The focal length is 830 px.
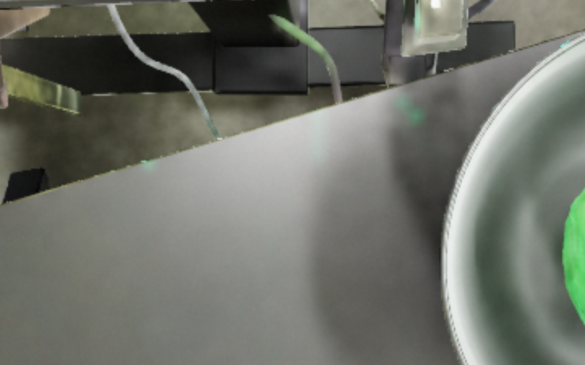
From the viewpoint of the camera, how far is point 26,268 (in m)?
0.351

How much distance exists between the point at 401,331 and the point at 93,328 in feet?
0.427

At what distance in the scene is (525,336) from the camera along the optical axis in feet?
1.082

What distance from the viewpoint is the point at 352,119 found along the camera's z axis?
0.345 m

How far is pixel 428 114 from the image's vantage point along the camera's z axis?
0.343 m

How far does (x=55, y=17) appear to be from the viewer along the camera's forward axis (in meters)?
1.098

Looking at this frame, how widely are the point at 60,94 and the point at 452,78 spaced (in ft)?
0.927

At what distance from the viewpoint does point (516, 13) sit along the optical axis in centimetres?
106.5

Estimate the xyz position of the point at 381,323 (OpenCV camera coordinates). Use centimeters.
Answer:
(3.7, 5.9, 34.3)

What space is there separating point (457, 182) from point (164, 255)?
0.440 ft

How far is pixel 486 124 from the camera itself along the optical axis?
0.907ft

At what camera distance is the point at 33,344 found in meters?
0.351

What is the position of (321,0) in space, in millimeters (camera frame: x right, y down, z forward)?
(38, -232, 1079)

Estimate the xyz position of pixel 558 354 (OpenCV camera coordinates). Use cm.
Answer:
(10.8, 7.0, 33.1)

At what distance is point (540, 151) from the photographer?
1.081 ft

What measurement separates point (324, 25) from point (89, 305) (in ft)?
2.566

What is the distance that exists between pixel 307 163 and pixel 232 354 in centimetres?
8.7
